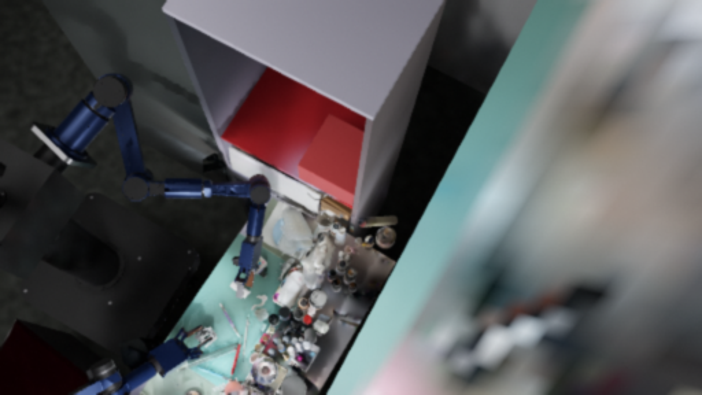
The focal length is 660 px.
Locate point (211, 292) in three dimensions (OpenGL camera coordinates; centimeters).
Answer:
(-45.2, -31.0, -215.3)

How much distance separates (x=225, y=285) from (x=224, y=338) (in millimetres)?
167

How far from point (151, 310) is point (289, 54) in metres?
1.450

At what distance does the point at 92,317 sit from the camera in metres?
2.471

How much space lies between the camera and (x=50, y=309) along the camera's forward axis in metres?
2.474

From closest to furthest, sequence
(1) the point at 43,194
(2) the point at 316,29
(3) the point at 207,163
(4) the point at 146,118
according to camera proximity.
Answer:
(2) the point at 316,29, (1) the point at 43,194, (3) the point at 207,163, (4) the point at 146,118

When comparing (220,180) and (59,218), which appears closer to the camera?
(59,218)

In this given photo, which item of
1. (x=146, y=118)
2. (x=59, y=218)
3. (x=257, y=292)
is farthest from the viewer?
(x=146, y=118)

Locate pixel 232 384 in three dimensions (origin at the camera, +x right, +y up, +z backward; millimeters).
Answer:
(-355, -561, -1985)

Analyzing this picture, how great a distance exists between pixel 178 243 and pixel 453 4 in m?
1.477

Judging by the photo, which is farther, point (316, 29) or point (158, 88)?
point (158, 88)

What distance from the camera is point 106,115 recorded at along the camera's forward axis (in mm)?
1840

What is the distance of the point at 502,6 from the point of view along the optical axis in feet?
8.536

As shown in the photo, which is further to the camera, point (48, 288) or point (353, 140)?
point (48, 288)

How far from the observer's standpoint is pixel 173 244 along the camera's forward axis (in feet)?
8.422

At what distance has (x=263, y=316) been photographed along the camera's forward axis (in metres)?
2.134

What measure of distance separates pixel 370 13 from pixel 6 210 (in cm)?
105.5

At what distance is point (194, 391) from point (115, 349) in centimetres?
57.3

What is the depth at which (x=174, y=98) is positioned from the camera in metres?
2.199

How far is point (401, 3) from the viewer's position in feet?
4.744

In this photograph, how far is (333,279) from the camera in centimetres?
211.8

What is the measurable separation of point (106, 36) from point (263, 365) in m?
1.110

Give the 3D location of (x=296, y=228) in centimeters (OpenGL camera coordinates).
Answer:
(-18.0, -10.3, -220.4)
